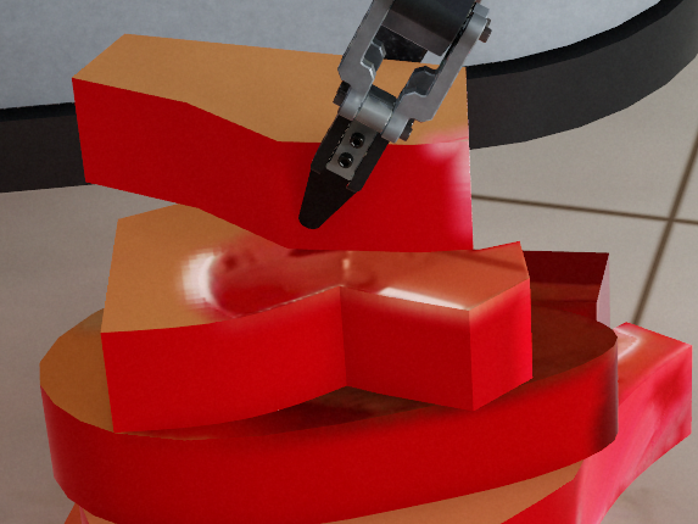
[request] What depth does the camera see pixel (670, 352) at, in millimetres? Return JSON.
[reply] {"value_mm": 1149}
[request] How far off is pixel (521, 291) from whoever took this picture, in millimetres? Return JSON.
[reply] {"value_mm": 1037}
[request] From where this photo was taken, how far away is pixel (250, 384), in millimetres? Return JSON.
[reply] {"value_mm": 1045}
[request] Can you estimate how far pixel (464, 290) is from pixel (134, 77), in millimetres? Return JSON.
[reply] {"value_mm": 146}
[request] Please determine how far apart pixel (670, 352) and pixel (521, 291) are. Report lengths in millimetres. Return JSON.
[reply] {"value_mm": 134}
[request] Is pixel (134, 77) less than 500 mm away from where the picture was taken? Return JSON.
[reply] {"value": false}
